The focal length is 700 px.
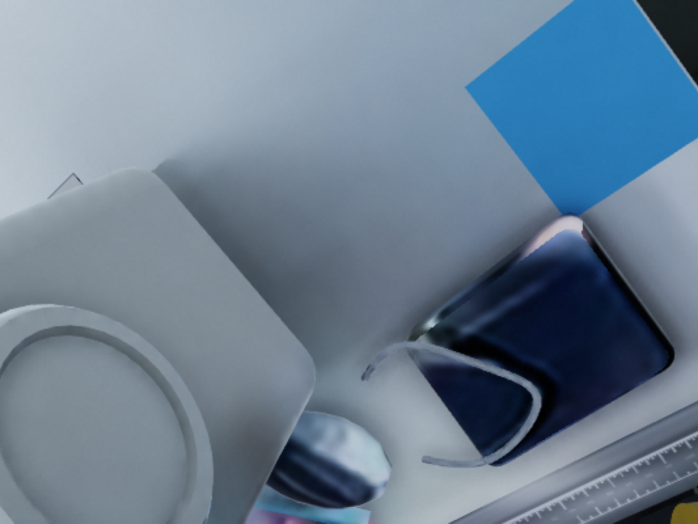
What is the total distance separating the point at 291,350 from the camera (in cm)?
31.0

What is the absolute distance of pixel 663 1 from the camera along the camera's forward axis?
0.926m

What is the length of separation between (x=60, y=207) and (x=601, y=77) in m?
0.211

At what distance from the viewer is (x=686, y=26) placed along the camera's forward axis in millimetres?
930

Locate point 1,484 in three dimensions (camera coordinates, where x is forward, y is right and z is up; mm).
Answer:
(140, -71, -46)

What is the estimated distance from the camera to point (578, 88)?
0.279m

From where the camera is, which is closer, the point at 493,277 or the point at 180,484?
the point at 180,484

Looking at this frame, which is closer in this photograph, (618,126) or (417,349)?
(618,126)

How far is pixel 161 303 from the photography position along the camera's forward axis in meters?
0.257

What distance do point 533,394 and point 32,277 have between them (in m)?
0.210

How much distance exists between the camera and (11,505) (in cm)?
13.9

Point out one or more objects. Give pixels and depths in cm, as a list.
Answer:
- dark blue square case [599, 343]: 29.9 cm
- cable [533, 391]: 30.8 cm

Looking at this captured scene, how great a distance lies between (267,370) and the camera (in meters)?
0.287

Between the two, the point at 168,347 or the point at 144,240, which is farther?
the point at 144,240

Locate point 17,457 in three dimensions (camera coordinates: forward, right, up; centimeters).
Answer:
(14.9, -7.2, -4.3)

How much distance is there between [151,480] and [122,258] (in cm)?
10.2

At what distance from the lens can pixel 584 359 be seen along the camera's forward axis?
0.302 meters

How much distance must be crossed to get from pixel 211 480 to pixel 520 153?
0.601 ft
